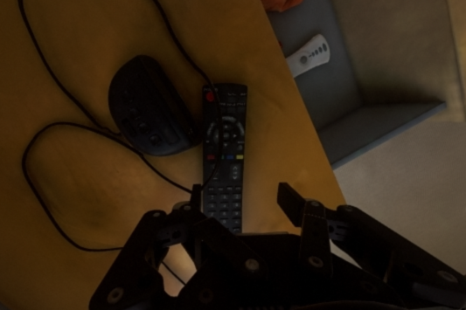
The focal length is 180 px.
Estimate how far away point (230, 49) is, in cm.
18.9
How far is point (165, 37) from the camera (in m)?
0.18
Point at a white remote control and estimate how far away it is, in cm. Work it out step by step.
Location: (321, 50)
Opposite edges: (303, 45), (313, 67)
Size in the image = sqrt((313 - 303)**2 + (67 - 45)**2) = 24 px
Actual size ~ 5.0 cm
Depth = focal length * actual size / size in the image = 180 * 5.0 / 24 = 37.5 cm
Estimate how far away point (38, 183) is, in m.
0.21
